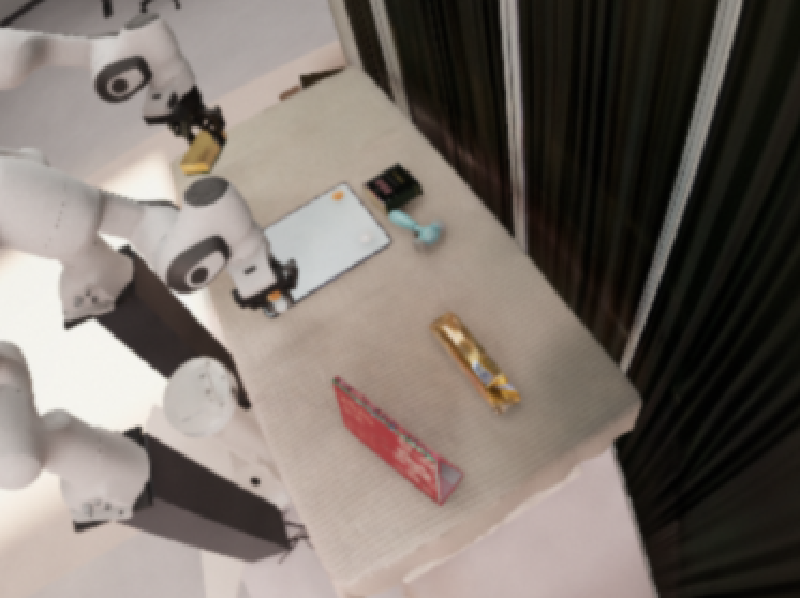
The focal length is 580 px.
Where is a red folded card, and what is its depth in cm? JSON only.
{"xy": [415, 455], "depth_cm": 80.8}
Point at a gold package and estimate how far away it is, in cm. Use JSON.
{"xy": [505, 393], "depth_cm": 96.1}
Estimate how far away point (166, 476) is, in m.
1.018
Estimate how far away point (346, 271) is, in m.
1.142
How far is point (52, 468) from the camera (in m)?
0.738
